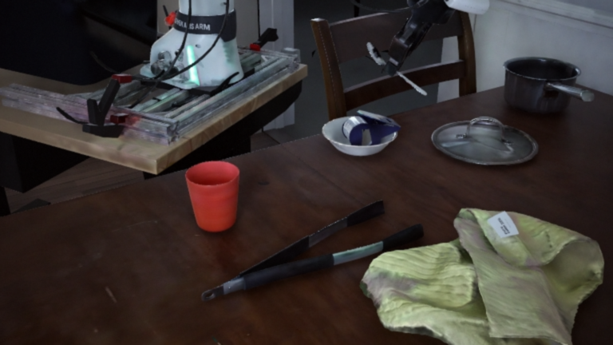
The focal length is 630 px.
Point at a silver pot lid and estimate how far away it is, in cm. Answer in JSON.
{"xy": [490, 140], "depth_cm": 116.0}
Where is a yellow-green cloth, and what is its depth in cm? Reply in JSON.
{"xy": [460, 278], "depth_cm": 72.8}
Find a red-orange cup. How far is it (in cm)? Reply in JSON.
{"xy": [221, 191], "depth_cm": 87.0}
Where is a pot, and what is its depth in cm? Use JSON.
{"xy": [525, 81], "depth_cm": 127.4}
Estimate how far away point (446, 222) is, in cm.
93.7
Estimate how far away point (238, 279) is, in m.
0.783
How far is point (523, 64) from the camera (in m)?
1.382
